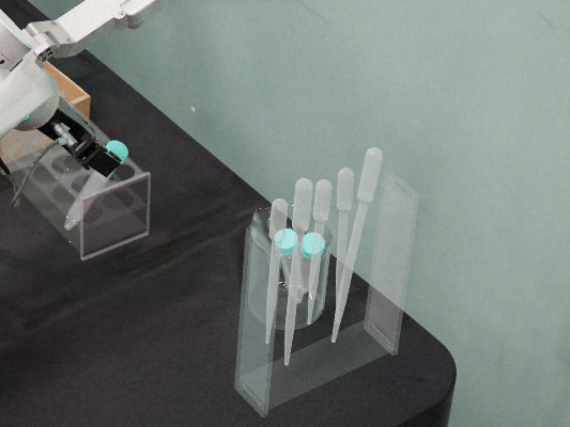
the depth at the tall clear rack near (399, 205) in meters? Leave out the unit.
1.76
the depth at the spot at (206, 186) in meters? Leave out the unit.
2.05
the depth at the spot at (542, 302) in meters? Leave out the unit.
2.22
